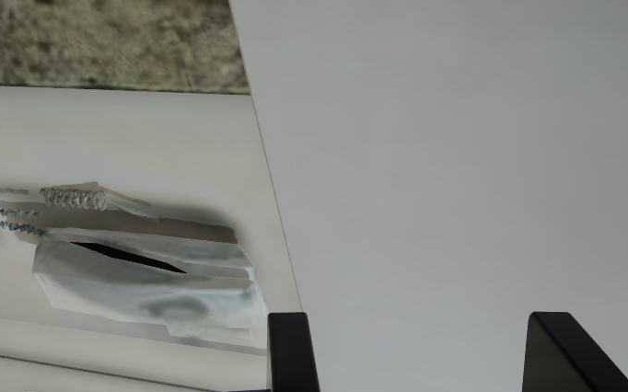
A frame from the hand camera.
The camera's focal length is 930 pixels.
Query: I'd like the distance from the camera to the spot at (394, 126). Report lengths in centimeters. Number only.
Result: 24.1
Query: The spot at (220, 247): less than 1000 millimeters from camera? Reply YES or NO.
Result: YES
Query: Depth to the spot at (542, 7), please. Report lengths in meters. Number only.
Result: 0.206
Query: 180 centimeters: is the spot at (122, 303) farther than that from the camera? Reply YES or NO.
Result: NO
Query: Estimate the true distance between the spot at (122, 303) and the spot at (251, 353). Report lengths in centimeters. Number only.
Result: 18.1
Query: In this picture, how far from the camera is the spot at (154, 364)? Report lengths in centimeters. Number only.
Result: 95.3
